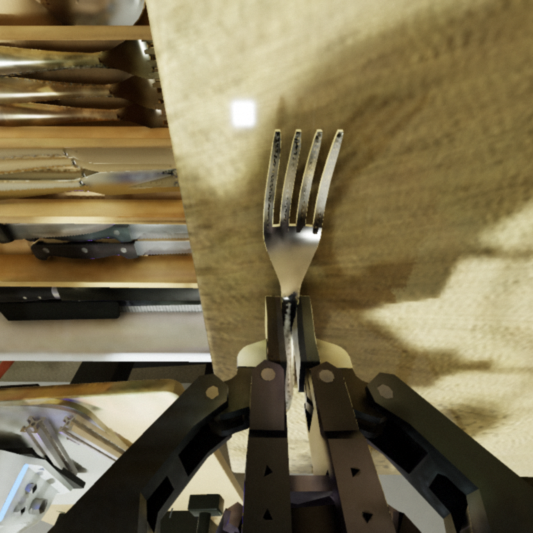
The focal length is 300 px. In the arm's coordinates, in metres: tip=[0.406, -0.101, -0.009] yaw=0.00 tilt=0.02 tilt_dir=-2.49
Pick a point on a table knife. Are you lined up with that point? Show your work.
Table knife: pixel (118, 182)
Where the gripper would land: (286, 298)
Error right in the picture: about -0.132 m
Error up in the picture: about 0.008 m
Picture right, in the arm's axes = (cos(yaw), sin(yaw)) = (cos(0.00), sin(0.00)) = (1.000, 0.000)
Picture up, in the arm's axes = (-sin(yaw), cos(yaw)) = (0.000, 1.000)
Move = error right * picture right + error up * picture up = -0.132 * (1.000, 0.000) + 0.008 * (0.000, 1.000) = (-0.132, 0.008) m
Target = tip + move = (0.406, -0.101) + (-0.132, 0.008) = (0.274, -0.093) m
Distance to move = sqrt((-0.132)^2 + 0.008^2) = 0.132 m
Lined up (within 0.02 m)? 0.132 >= 0.02, so no
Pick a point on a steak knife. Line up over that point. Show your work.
Steak knife: pixel (56, 248)
Where the gripper would land: (286, 298)
Error right in the picture: about -0.217 m
Error up in the picture: about -0.062 m, ignoring height (the point only appears above the landing spot because of the viewpoint)
Picture right, in the arm's axes = (cos(yaw), sin(yaw)) = (cos(0.00), sin(0.00)) = (1.000, 0.000)
Picture up, in the arm's axes = (-sin(yaw), cos(yaw)) = (0.000, 1.000)
Move = error right * picture right + error up * picture up = -0.217 * (1.000, 0.000) + (-0.062) * (0.000, 1.000) = (-0.217, -0.062) m
Target = tip + move = (0.406, -0.101) + (-0.217, -0.062) = (0.189, -0.163) m
Distance to move = sqrt((-0.217)^2 + (-0.062)^2) = 0.226 m
Lined up before the move (within 0.02 m)? 0.226 >= 0.02, so no
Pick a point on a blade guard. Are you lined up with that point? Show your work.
Blade guard: pixel (110, 308)
Where the gripper would land: (286, 298)
Error right in the picture: about -0.194 m
Error up in the picture: about -0.153 m
Picture right, in the arm's axes = (cos(yaw), sin(yaw)) = (cos(0.00), sin(0.00)) = (1.000, 0.000)
Picture up, in the arm's axes = (-sin(yaw), cos(yaw)) = (0.000, 1.000)
Move = error right * picture right + error up * picture up = -0.194 * (1.000, 0.000) + (-0.153) * (0.000, 1.000) = (-0.194, -0.153) m
Target = tip + move = (0.406, -0.101) + (-0.194, -0.153) = (0.212, -0.254) m
Distance to move = sqrt((-0.194)^2 + (-0.153)^2) = 0.247 m
Lined up (within 0.02 m)? 0.247 >= 0.02, so no
